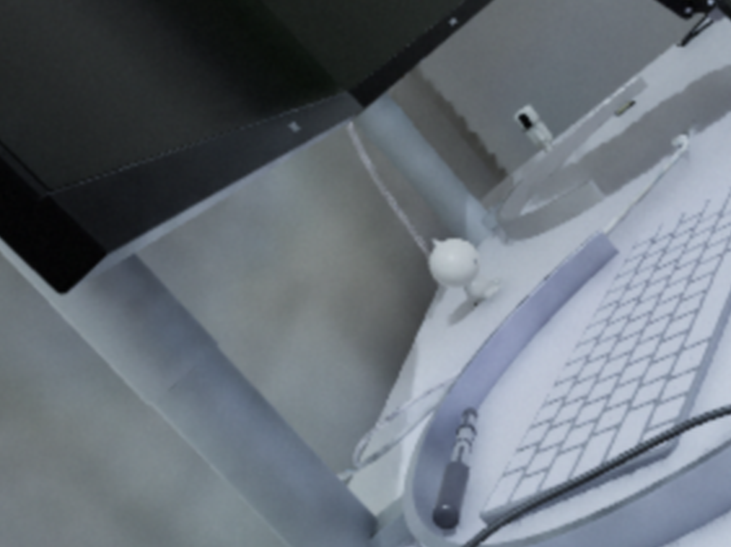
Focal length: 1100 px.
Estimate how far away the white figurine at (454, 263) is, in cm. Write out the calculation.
Real size ≈ 6.9 cm
Edges: (432, 241), (489, 297)
Size in pixels = √((489 − 432)² + (297 − 241)²) = 80 px
Distance = focal length × real size / size in pixels = 1100 × 6.9 / 80 = 94.9 cm
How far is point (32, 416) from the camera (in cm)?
58.9
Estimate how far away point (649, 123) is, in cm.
110.0
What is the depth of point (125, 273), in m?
0.542
